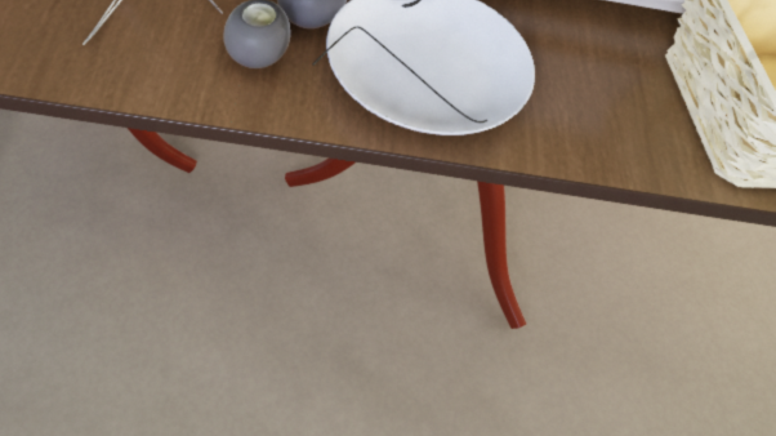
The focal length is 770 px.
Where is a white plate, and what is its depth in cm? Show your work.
Location: (380, 47)
Edge pixels: (335, 16), (525, 102)
Span in the image = √((525 − 335)² + (102 − 16)²) = 209 px
Physical span ≈ 22.3 cm
Depth = focal length × physical span / span in the image = 770 × 22.3 / 209 = 82.2 cm
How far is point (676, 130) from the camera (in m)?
0.827
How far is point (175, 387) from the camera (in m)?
1.402
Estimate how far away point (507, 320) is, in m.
1.523
